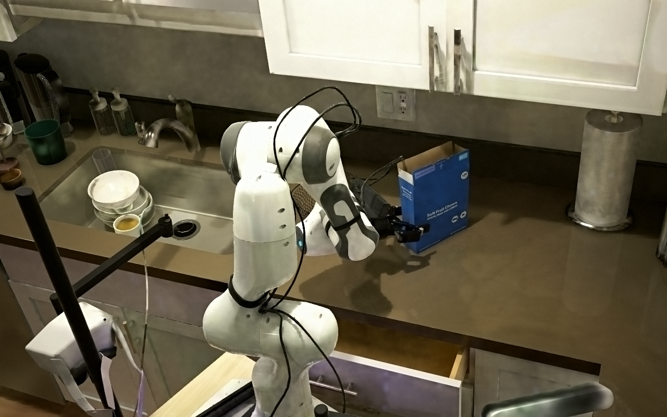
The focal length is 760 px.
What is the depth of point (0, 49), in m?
2.60
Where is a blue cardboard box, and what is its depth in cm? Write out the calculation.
Pixel: (429, 199)
Edges: (432, 148), (439, 242)
Size in the image = √((439 − 432)² + (242 − 148)²) = 94 px
Actual size ≈ 25.4 cm
Depth = focal length × actual size / size in the image = 760 × 25.4 / 94 = 205.4 cm
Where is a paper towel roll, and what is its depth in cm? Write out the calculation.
Pixel: (620, 148)
Edges: (579, 165), (634, 171)
Size in the image = √((634 − 579)² + (171 − 165)²) = 55 px
Actual size ≈ 13.0 cm
Depth = focal length × actual size / size in the image = 760 × 13.0 / 55 = 179.6 cm
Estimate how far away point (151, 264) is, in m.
2.02
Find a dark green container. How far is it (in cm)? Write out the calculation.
Pixel: (48, 142)
Edges: (39, 120), (51, 164)
Size in the image = √((51 − 39)² + (164 − 120)²) = 46 px
Actual size ≈ 15.3 cm
Depth = focal length × actual size / size in the image = 760 × 15.3 / 46 = 252.8 cm
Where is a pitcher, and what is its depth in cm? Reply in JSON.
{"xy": [44, 80], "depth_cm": 241.5}
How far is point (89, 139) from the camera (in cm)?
255.9
